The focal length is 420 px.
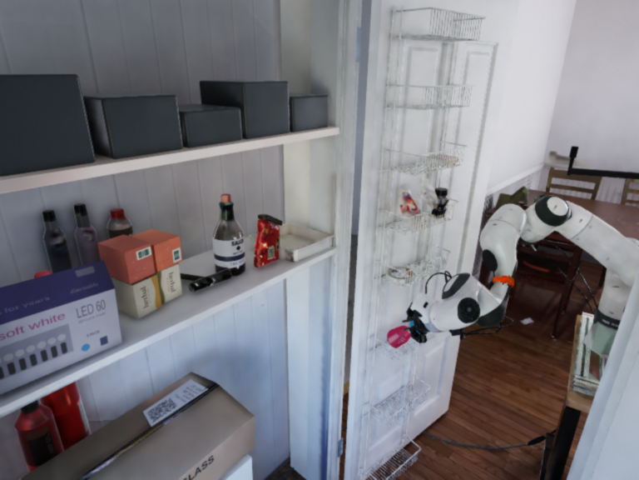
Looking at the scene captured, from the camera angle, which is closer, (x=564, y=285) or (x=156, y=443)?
(x=156, y=443)

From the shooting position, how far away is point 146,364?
127.5 cm

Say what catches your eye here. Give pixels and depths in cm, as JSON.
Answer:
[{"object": "purple led bulb box", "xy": [29, 338], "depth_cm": 75.0}, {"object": "red box", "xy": [132, 256], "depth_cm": 93.0}, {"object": "tea box", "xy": [138, 306], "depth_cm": 96.4}, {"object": "dark bottle", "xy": [53, 237], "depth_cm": 95.1}, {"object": "sauce bottle", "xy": [235, 254], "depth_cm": 115.3}]

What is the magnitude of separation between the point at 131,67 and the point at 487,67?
1233 millimetres

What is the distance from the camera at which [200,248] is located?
1320mm

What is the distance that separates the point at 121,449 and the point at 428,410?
1.592 m

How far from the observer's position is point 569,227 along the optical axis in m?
1.379

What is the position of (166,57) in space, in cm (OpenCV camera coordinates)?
(-39.6, -47.2, 108.6)

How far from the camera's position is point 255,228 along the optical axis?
147.8 centimetres

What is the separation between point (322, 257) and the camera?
51.91 inches

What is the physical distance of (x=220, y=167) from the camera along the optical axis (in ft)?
4.266

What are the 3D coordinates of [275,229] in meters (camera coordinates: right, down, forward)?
(-0.127, -0.030, 1.213)

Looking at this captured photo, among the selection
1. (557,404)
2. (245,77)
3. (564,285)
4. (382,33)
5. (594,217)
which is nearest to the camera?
(382,33)

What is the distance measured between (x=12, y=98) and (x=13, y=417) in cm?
79.9

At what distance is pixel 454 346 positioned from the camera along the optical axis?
6.942 ft

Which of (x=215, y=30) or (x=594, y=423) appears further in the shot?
(x=215, y=30)

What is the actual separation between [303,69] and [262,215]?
0.477 m

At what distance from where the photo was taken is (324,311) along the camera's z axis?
148.6cm
